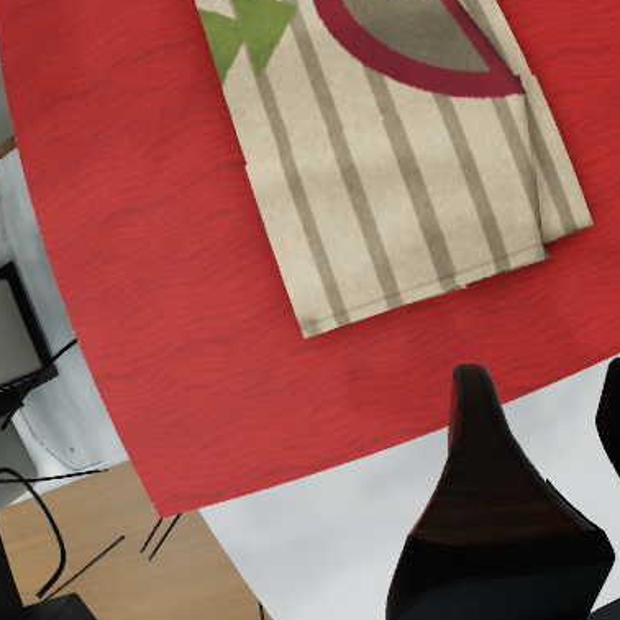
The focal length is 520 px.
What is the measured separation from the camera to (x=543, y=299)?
24.6cm

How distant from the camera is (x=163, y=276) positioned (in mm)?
271

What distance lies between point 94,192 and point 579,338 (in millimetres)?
274

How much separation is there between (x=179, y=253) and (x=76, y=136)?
0.10 meters

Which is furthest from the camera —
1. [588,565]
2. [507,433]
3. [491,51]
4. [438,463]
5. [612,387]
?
[438,463]

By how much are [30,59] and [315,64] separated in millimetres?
184

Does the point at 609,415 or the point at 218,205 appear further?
the point at 218,205

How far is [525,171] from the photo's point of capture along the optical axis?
224mm

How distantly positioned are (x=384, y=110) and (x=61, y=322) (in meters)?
0.64

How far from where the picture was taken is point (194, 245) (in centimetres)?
26.6

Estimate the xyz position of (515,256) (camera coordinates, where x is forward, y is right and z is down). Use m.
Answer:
(0.229, 0.096, -0.025)

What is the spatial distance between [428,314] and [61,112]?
0.24m

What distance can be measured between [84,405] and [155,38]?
23.90 inches

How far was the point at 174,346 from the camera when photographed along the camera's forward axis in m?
0.27

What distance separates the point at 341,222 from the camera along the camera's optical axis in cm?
23.8

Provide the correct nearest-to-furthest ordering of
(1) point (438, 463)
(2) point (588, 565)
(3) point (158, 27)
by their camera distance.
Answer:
(2) point (588, 565), (3) point (158, 27), (1) point (438, 463)

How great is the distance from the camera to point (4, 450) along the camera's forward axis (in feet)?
2.29

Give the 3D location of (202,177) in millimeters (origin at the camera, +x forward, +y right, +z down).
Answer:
(261, -57, -68)

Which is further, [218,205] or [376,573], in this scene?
[376,573]

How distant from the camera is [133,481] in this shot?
1.24m

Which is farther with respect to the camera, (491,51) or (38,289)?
(38,289)

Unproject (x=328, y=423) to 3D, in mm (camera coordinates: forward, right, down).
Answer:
(269, 9, 59)

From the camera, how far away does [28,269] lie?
713 millimetres
